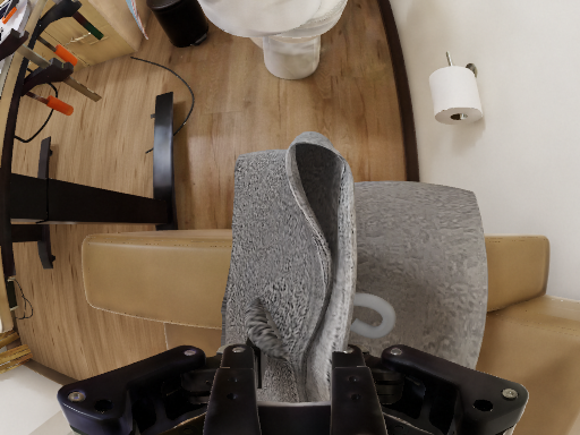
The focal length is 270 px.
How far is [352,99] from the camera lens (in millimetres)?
987

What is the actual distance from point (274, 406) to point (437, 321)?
0.200 m

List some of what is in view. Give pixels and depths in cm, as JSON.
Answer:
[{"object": "toilet paper roll", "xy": [453, 101], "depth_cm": 45.8}]

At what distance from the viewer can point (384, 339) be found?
0.243 metres

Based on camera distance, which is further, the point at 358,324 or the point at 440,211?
the point at 440,211

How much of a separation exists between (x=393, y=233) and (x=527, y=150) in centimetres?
39.0

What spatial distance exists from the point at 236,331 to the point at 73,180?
4.392 ft

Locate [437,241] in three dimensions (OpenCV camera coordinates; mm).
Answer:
(136, 22, 220)

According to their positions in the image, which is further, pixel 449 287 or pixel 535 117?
pixel 535 117

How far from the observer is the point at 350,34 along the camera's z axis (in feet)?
3.275

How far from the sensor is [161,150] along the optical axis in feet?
2.978

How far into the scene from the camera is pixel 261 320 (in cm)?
10.9

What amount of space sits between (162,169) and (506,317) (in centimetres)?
104.1

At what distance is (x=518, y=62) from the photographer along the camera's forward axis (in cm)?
32.9

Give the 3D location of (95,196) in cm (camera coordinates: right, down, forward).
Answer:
(-44.0, -4.7, 49.7)

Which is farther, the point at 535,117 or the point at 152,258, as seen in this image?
the point at 535,117

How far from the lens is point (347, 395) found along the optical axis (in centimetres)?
5.6

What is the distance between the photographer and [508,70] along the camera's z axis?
0.365m
